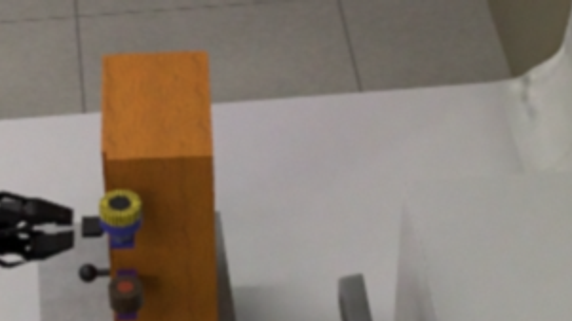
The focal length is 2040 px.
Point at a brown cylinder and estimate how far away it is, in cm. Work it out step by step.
Location: (122, 289)
Edges: (126, 275), (126, 314)
Size in the image = 314 - 275 = 39 px
True size ≈ 4.7 cm
Depth = focal length * true size / size in the image = 2040 * 4.7 / 39 = 245.8 cm
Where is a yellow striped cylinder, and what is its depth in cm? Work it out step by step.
Location: (126, 207)
Edges: (120, 189), (120, 242)
Size in the image = 242 - 189 = 53 px
True size ≈ 6.0 cm
Depth = focal length * true size / size in the image = 2040 * 6.0 / 53 = 230.9 cm
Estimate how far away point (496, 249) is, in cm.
230.9
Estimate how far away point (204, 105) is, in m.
2.397
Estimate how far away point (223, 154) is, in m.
3.090
